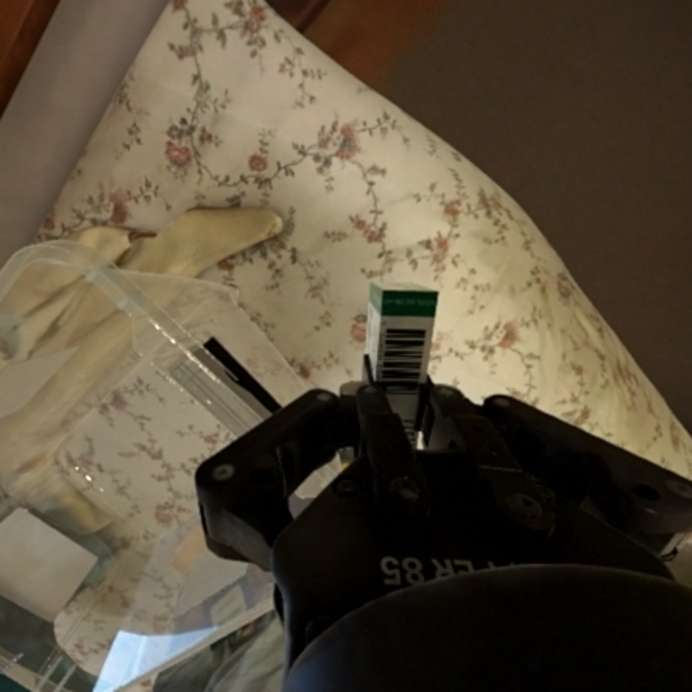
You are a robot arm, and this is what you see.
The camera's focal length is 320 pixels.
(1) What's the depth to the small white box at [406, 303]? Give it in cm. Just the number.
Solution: 12.9
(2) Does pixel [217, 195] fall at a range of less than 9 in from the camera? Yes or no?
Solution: no
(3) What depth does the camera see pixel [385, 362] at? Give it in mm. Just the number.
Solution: 135
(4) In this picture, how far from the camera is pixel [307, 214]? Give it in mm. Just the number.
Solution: 466
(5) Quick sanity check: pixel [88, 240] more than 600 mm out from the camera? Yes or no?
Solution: no
